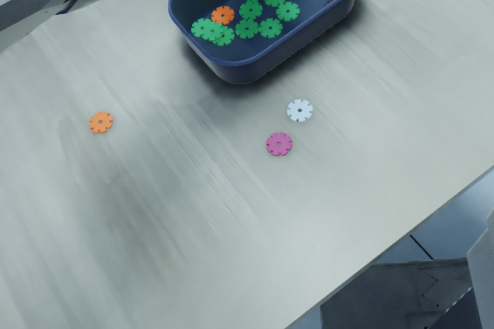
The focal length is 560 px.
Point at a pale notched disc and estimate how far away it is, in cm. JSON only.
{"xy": [304, 109], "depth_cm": 71.0}
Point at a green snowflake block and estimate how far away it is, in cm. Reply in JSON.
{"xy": [289, 7], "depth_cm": 78.3}
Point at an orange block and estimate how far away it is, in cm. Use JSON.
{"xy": [103, 118], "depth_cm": 74.7}
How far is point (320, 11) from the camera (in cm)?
69.4
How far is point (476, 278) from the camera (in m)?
0.612
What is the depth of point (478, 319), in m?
0.691
